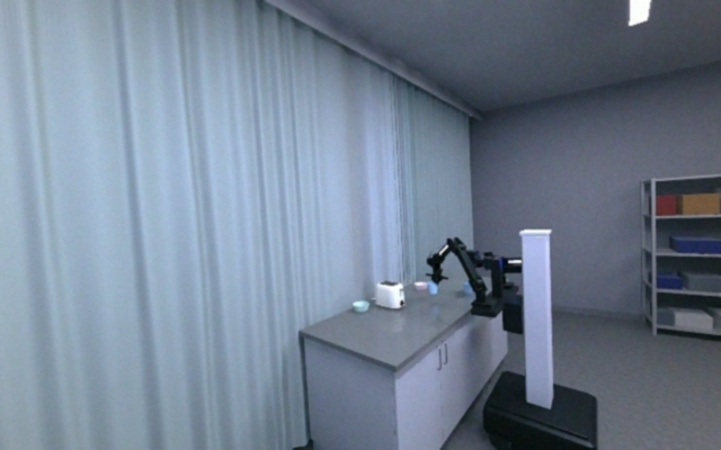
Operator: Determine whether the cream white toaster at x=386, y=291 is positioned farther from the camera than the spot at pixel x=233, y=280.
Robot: yes
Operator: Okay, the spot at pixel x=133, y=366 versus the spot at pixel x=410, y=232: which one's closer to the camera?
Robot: the spot at pixel x=133, y=366
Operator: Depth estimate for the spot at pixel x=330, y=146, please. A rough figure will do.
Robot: 213 cm
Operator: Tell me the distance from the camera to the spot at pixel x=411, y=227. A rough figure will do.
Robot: 293 cm
